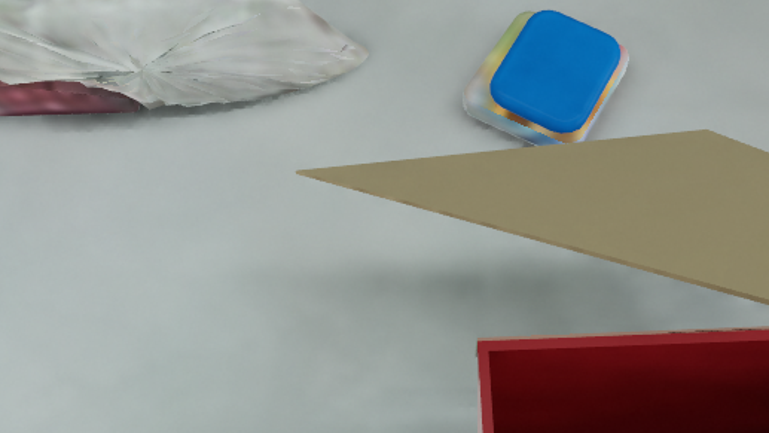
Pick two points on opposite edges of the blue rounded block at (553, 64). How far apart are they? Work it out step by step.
Actual size ≈ 11.0 cm
Edge pixels: (512, 135), (579, 20)
Apparent size = √((579 - 512)² + (135 - 20)²) = 133 px
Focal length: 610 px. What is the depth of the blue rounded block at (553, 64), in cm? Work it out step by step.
Distance from the camera = focal length × actual size / apparent size = 610 × 11.0 / 133 = 50.5 cm
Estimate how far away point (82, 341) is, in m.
0.45
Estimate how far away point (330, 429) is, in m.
0.41
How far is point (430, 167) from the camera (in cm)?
31.3
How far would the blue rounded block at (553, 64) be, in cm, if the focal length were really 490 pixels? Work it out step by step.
Distance from the camera = focal length × actual size / apparent size = 490 × 11.0 / 133 = 40.5 cm
